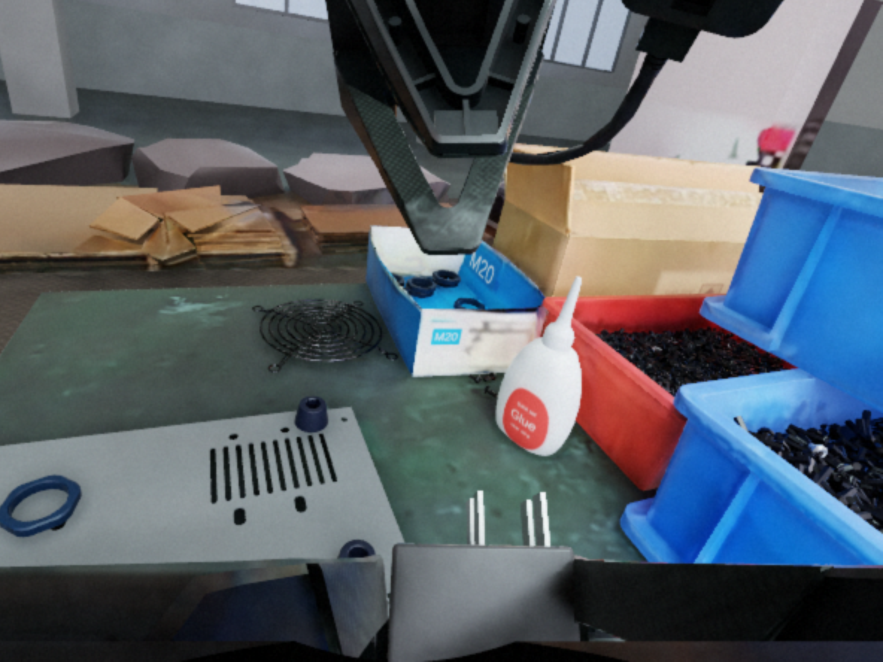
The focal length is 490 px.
What translation of the gripper, in its own frame, lands the fingertips on the white glue bottle near (542, 424) (centimetres)? Positive means left and up and forward. -6, +0, +18
How far past the fingertips, in the pointing direction, is the lock nut near (69, 507) (centimetres)? 11
How much do the fingers need to go left or right to get in line with the lock nut near (69, 507) (centimetres)? Count left as positive. +15
